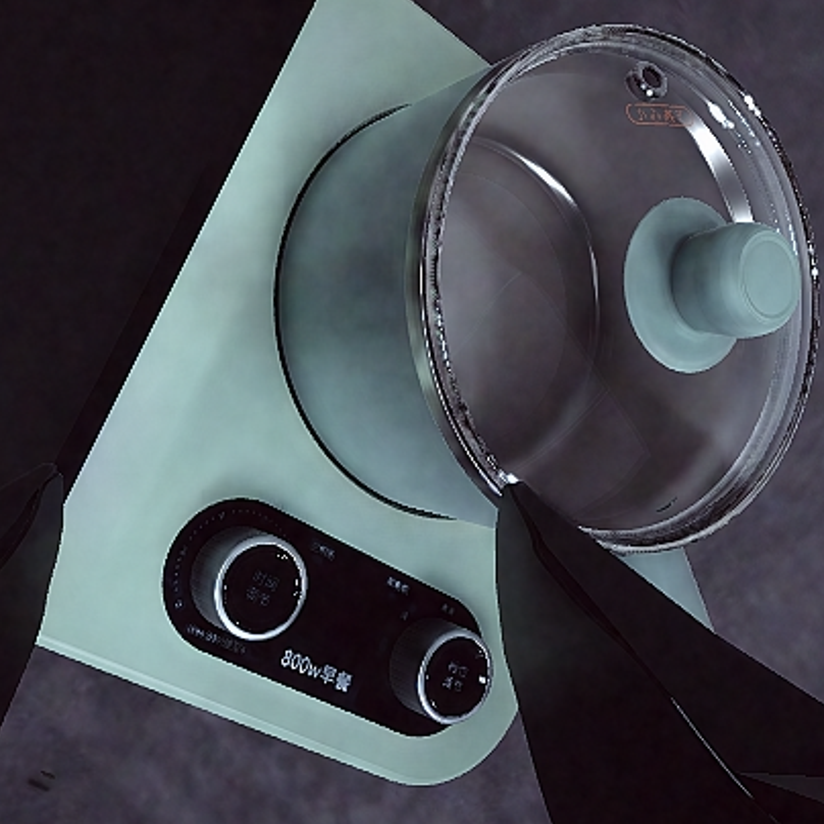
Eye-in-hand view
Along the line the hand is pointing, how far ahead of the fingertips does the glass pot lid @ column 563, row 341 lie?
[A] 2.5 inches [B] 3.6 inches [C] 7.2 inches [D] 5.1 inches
D
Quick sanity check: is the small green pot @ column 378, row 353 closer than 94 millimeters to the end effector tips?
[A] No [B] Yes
A
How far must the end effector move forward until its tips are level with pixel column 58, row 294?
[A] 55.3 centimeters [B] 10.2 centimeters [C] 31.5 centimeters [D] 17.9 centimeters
D
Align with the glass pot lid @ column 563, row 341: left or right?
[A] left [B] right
B
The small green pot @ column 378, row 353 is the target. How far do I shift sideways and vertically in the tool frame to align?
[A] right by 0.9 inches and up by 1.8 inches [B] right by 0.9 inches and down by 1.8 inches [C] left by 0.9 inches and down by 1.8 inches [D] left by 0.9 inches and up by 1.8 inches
B
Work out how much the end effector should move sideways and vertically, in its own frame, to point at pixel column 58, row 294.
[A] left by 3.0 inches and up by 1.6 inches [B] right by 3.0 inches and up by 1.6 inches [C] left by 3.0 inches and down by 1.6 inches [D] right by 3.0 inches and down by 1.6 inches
C
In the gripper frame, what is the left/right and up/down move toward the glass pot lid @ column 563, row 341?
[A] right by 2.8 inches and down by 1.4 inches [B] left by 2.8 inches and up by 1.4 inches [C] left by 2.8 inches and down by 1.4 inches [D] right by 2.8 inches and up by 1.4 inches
A
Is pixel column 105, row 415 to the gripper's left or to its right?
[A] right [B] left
B
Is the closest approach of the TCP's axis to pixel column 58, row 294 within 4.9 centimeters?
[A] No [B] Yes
A
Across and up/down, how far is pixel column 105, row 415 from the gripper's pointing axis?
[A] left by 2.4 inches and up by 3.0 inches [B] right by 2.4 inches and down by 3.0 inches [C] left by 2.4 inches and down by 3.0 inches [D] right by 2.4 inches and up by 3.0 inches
C
